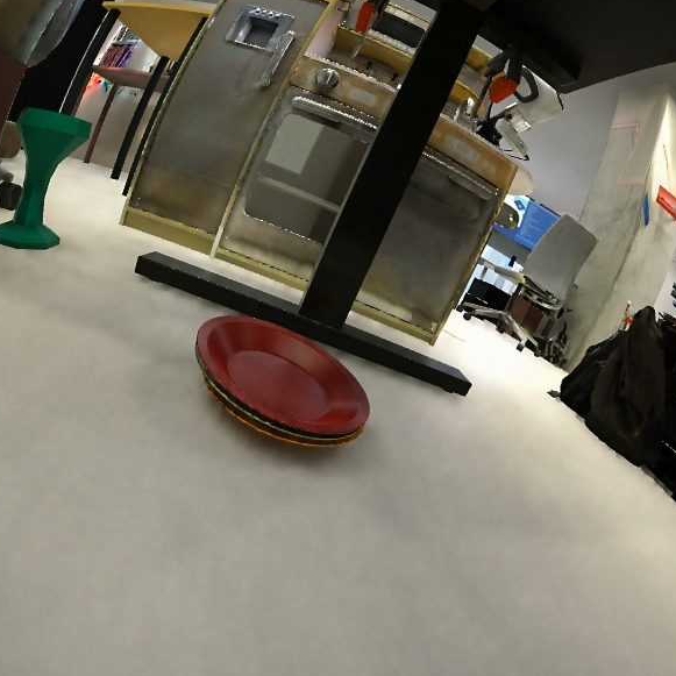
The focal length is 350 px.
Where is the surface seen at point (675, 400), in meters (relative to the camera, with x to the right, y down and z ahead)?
(1.046, 0.186, 0.725)

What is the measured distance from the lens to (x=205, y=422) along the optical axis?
0.264m

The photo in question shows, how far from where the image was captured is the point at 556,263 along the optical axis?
2.227 m

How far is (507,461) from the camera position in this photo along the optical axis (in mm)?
434

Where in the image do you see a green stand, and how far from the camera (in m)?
(57, 135), 0.340 m

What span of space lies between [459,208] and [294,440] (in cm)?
77.6

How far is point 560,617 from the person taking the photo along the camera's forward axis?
0.182 m

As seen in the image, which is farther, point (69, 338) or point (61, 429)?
point (69, 338)

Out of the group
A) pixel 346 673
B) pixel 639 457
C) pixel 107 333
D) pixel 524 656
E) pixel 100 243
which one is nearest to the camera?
pixel 346 673

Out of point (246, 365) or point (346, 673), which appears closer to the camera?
point (346, 673)

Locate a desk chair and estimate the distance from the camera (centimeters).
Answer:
(559, 247), 217.0 centimeters

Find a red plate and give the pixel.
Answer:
(282, 375)

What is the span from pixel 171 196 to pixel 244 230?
21.2 cm

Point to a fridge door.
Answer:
(261,50)

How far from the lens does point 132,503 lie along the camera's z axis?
0.163m

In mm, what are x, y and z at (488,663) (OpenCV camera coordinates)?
(93, 199, 136)

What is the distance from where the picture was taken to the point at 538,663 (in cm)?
13.7

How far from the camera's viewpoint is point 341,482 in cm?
26.9

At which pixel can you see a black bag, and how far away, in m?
(637, 431), 0.701 m

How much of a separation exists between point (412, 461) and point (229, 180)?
73.1cm

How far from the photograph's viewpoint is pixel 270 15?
605 mm

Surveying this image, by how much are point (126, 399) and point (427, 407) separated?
15.71 inches
